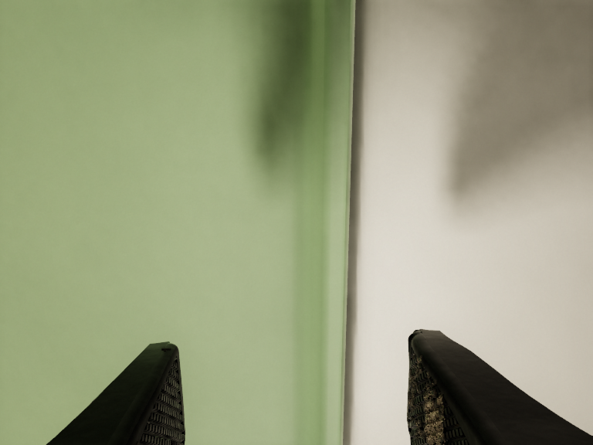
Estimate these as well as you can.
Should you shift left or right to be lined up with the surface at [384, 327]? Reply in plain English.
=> The surface at [384, 327] is positioned to the gripper's right.
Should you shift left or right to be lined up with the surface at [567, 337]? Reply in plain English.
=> The surface at [567, 337] is positioned to the gripper's right.
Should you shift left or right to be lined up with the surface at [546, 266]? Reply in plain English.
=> The surface at [546, 266] is positioned to the gripper's right.
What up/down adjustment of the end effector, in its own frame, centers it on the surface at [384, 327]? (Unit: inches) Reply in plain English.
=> The up/down move of the end effector in its own frame that lines it up with the surface at [384, 327] is 0.7 in down.
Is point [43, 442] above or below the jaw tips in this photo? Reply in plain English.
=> Point [43, 442] appears below the jaw tips in the photo.
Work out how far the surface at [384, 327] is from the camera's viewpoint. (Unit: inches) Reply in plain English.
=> From the viewpoint of this photo, the surface at [384, 327] is 6.6 in away.
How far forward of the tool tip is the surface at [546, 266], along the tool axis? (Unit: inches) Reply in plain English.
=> The along-axis distance from the fingertips to the surface at [546, 266] works out to 1.4 in.
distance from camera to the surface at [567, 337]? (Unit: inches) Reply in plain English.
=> By my estimate, the surface at [567, 337] is 6.2 in from the camera.
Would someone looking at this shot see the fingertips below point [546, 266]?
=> Yes.
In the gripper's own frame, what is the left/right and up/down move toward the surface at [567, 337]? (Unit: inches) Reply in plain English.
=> The sideways and vertical offset from the gripper's axis to the surface at [567, 337] is 2.8 in right and 0.6 in down.
